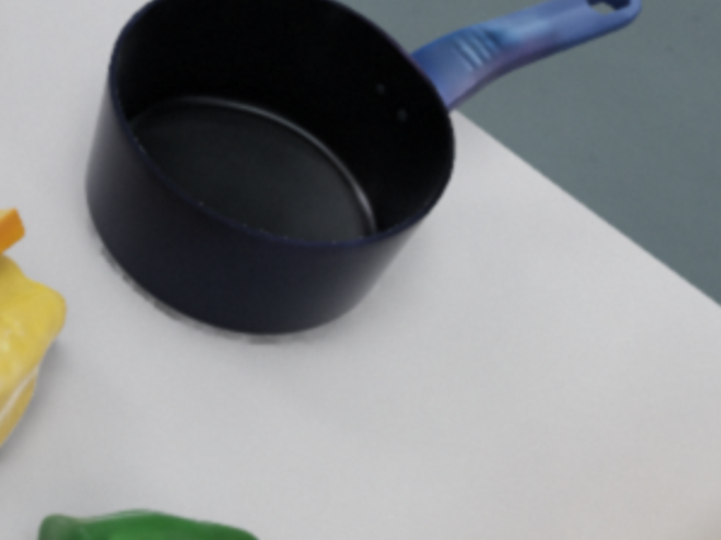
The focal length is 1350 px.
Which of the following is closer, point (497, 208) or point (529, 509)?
point (529, 509)

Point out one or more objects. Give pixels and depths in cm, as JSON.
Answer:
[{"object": "black pan", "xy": [268, 218], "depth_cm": 71.4}]

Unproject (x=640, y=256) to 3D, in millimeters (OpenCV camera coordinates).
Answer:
(159, -8, 801)

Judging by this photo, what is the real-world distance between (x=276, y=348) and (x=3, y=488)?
15.9 cm

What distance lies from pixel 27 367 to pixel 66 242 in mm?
122

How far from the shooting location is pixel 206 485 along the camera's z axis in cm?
61.1

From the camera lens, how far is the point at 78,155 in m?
0.697

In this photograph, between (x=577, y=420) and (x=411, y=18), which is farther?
(x=411, y=18)

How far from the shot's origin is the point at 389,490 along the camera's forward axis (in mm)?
645

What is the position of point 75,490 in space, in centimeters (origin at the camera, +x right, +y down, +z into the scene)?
(-12.5, 9.7, 58.5)

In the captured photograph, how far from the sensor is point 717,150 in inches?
83.65

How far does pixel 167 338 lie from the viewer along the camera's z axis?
0.650 meters

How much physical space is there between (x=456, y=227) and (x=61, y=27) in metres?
0.249

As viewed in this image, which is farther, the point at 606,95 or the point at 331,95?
the point at 606,95

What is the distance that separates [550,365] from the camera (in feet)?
2.388

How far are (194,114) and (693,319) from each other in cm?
30.3

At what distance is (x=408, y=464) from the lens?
2.159 ft

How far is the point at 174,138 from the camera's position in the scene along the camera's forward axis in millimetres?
723
